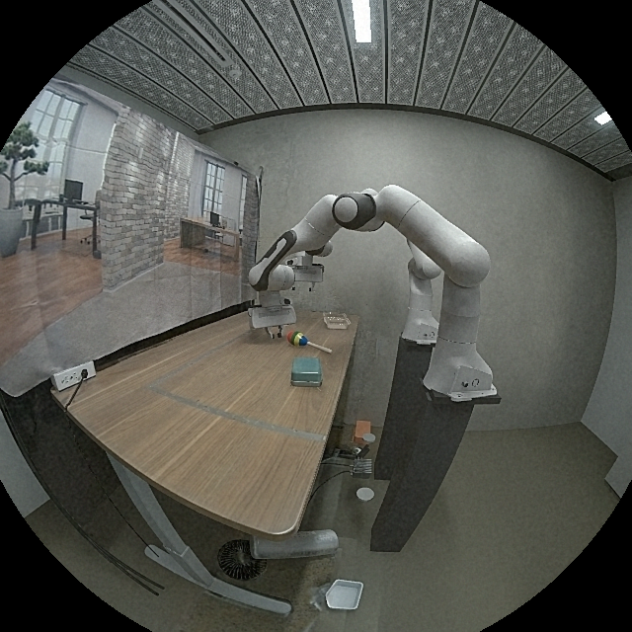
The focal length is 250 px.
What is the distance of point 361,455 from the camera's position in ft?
3.286

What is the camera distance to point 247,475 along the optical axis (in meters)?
0.307

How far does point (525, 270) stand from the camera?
128.6 centimetres

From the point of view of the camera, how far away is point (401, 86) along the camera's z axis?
0.991 m

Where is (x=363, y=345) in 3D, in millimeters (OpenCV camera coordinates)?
(331, 201, 1663)

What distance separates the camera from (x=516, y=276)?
1315 mm

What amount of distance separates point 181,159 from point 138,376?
82.6cm

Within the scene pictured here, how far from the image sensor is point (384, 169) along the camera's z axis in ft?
4.613

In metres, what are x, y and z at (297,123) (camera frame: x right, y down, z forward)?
(-0.138, -1.453, 1.455)

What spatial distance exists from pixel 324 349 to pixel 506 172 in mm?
1805

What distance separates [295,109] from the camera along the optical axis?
1.379m

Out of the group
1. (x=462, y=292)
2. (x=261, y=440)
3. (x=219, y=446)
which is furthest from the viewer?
(x=462, y=292)

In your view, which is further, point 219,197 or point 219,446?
point 219,197

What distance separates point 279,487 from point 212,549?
3.163 feet

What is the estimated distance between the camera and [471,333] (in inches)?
20.45

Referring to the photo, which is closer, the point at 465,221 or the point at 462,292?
the point at 462,292

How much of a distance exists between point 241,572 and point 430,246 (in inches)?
51.63
